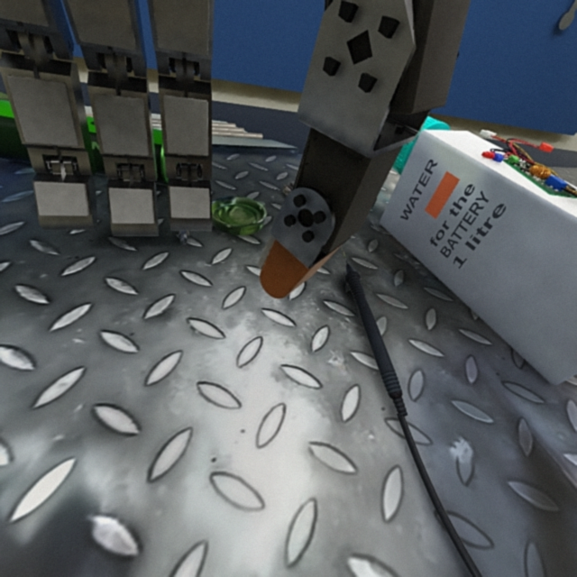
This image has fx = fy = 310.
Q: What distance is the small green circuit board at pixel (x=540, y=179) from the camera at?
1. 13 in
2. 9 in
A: 2
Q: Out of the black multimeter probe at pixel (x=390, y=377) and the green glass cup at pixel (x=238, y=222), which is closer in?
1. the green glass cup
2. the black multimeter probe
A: 2
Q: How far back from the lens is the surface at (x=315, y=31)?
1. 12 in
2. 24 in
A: 2
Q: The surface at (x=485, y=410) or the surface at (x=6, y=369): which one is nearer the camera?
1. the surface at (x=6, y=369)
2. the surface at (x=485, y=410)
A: 1
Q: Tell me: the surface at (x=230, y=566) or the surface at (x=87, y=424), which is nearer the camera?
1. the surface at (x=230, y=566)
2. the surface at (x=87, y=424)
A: 1
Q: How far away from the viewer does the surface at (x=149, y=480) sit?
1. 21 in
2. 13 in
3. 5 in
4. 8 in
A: 3
